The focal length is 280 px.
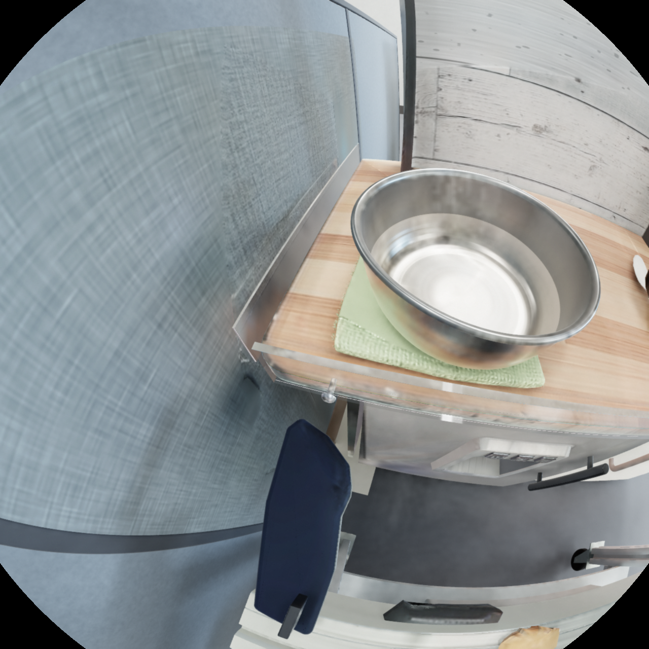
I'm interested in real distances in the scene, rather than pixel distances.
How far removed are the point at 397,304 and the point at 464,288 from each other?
0.071 m

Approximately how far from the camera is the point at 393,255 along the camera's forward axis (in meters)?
0.155

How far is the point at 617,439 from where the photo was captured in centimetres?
13.9

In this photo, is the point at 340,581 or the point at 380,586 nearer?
the point at 340,581

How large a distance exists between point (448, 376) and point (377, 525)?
541 mm

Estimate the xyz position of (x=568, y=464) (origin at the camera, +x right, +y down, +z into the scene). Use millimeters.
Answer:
(317, 182, 228)

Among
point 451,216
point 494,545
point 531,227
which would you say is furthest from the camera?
point 494,545

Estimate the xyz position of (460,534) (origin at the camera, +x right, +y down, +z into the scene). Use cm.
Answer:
(29.4, 45.2, 42.8)

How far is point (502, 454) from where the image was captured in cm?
19.9

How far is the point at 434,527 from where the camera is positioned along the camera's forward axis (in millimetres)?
450

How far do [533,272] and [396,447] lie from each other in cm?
26.4

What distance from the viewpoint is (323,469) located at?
10.1 cm

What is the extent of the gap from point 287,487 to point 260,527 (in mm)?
298

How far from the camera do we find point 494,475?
299 millimetres

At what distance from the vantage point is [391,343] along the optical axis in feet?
0.417

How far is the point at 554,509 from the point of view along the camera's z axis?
39.5cm

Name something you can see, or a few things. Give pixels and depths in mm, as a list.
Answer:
- silver metal container (458, 237): 158 mm

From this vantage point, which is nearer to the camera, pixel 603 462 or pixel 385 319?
pixel 385 319
